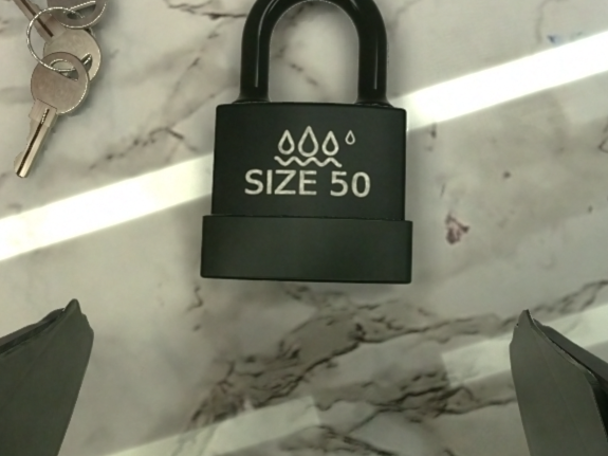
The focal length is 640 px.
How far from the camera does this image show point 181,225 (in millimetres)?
196

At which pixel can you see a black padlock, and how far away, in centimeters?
(291,222), 16.6 centimeters

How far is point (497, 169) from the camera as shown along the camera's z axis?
190 mm

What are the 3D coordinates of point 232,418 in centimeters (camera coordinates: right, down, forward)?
(-2.2, 5.8, 19.6)

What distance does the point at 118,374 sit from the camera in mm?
198

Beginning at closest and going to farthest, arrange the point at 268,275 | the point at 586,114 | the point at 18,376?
the point at 18,376
the point at 268,275
the point at 586,114

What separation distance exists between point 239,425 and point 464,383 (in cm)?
6.9

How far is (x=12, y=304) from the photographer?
200mm

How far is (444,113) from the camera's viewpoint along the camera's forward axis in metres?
0.19

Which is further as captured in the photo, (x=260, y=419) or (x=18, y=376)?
(x=260, y=419)

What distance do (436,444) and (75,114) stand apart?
0.488ft

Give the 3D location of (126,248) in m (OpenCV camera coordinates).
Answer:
(-0.054, 0.006, 0.198)

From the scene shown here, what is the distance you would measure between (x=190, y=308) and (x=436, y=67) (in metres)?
0.10

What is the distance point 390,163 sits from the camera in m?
0.17

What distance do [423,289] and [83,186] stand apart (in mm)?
109

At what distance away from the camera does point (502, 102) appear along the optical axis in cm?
18.9

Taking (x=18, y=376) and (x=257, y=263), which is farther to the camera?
(x=257, y=263)

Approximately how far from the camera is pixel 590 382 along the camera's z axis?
0.338 feet
